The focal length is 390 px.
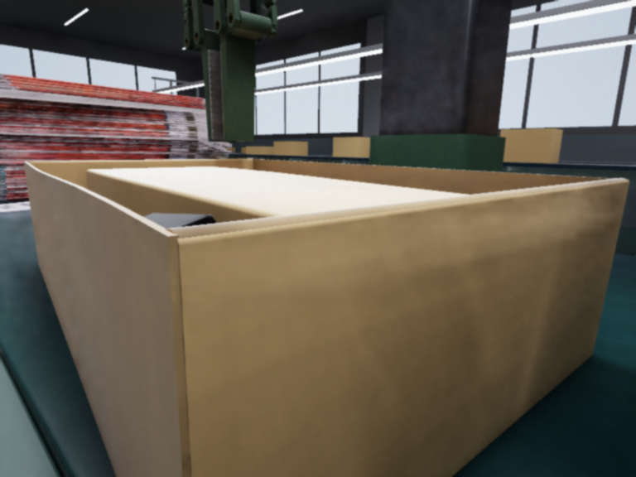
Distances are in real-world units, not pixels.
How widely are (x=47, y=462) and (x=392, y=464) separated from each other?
8.6 cm

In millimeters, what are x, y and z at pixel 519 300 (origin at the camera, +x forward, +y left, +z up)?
(96, -49, -15)

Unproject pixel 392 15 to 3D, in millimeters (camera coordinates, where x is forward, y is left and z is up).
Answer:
(509, -97, 289)

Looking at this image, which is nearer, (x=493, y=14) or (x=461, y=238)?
(x=461, y=238)

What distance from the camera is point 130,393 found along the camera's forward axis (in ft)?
0.219

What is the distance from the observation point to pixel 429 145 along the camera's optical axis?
492 mm

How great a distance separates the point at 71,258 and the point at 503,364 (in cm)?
11.5

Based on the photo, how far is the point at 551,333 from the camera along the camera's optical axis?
0.115m

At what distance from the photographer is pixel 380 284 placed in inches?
2.42

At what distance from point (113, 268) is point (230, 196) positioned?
49 millimetres

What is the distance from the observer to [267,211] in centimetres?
8.5

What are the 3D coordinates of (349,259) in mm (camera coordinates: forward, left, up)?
(56, -4, -3)

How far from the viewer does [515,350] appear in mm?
101

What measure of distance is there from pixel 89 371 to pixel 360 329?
0.279 ft

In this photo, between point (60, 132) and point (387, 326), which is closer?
point (387, 326)

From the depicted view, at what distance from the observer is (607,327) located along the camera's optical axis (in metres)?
0.173

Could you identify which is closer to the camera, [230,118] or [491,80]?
[230,118]

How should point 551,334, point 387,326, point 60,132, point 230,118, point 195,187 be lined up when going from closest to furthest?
point 387,326 < point 551,334 < point 195,187 < point 230,118 < point 60,132

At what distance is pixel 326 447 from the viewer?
2.41 inches

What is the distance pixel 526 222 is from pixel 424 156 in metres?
0.430

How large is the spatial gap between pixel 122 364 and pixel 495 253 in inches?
2.98

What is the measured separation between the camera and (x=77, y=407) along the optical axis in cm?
11.5

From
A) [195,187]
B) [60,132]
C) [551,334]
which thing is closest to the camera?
[551,334]
